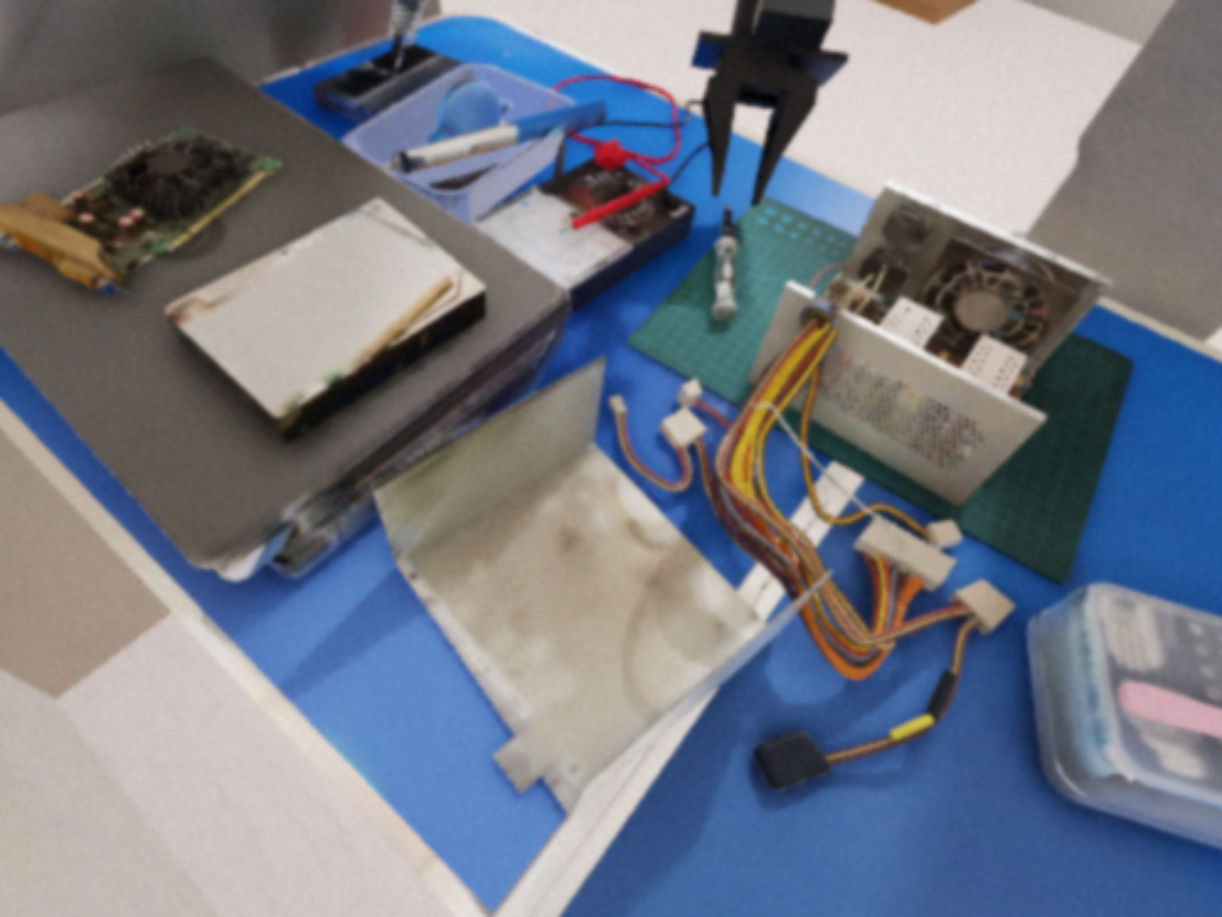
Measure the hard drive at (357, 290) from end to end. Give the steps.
Physical span ≈ 14.0 cm
Endpoints: (219, 380), (433, 242)
Span in the image = √((433 - 219)² + (380 - 242)²) = 255 px
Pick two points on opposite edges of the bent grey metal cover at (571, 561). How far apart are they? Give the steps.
Physical span ≈ 15.7 cm
Endpoints: (460, 435), (697, 705)
Span in the image = √((697 - 460)² + (705 - 435)²) = 359 px
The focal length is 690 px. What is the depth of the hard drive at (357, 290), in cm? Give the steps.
Distance = focal length · physical span / span in the image = 690 · 14.0 / 255 = 37.9 cm
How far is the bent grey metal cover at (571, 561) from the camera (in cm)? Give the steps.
Distance = focal length · physical span / span in the image = 690 · 15.7 / 359 = 30.2 cm
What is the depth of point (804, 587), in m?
0.327
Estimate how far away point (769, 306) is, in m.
0.498
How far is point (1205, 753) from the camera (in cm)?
28.3
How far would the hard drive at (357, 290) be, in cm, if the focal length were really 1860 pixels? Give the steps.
Distance = focal length · physical span / span in the image = 1860 · 14.0 / 255 = 102.1 cm
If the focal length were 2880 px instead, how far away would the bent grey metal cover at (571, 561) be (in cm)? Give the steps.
Distance = focal length · physical span / span in the image = 2880 · 15.7 / 359 = 125.9 cm
